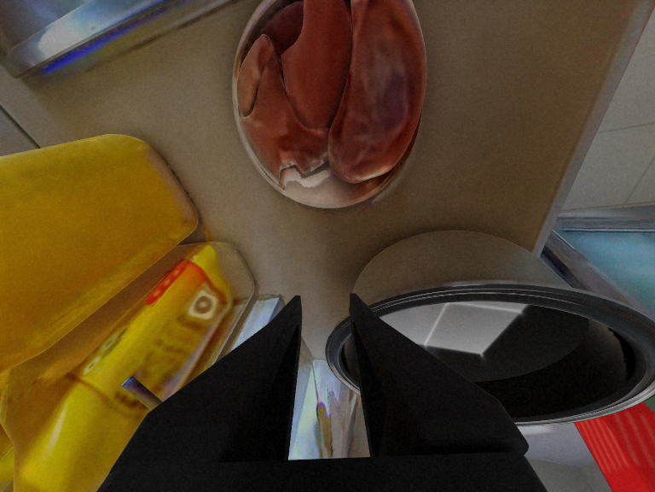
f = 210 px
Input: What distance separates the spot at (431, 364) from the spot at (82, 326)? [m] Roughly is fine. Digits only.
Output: 0.32
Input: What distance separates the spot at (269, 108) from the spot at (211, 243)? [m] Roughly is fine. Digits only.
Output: 0.21
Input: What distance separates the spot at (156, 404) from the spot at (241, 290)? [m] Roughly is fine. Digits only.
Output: 0.18
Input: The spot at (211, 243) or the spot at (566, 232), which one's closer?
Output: spot at (211, 243)
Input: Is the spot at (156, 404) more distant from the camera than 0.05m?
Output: Yes.
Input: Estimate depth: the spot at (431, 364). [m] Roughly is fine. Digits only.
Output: 0.05
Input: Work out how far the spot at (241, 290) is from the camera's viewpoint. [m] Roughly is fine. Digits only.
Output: 0.31
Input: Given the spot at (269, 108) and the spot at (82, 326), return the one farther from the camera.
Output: spot at (82, 326)
